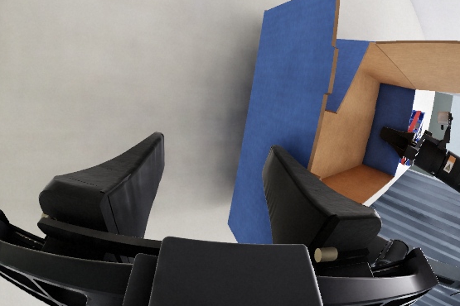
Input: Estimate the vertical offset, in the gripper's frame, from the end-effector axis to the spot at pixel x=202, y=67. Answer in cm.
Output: up: 2.9 centimeters
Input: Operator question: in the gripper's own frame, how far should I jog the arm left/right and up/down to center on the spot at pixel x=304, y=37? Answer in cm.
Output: right: 4.5 centimeters and up: 5.9 centimeters
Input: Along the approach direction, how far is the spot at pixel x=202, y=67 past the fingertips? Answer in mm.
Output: 70 millimeters
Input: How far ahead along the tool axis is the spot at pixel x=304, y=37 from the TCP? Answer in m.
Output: 0.015 meters
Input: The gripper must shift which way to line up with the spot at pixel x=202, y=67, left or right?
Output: left
